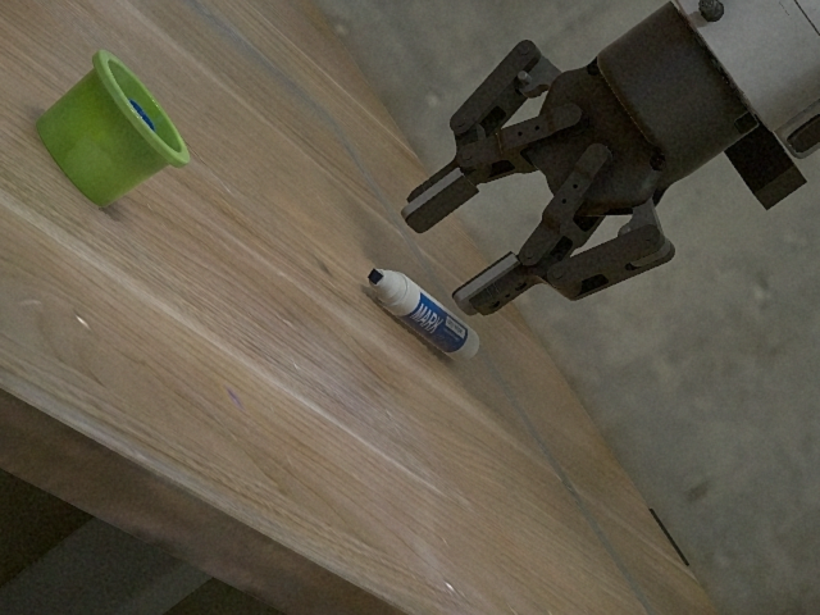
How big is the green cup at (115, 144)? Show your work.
True size ≈ 4.2 cm
Endpoints: (72, 87), (143, 181)
Size in the image = sqrt((143 - 72)^2 + (181 - 87)^2) = 118 px
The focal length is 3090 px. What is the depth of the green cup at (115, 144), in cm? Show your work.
Depth = focal length * true size / size in the image = 3090 * 4.2 / 118 = 110.0 cm
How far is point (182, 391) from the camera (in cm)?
104.2
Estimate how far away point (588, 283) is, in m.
1.508
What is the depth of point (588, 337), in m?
1.916
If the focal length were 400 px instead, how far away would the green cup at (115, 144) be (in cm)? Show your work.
Depth = focal length * true size / size in the image = 400 * 4.2 / 118 = 14.2 cm
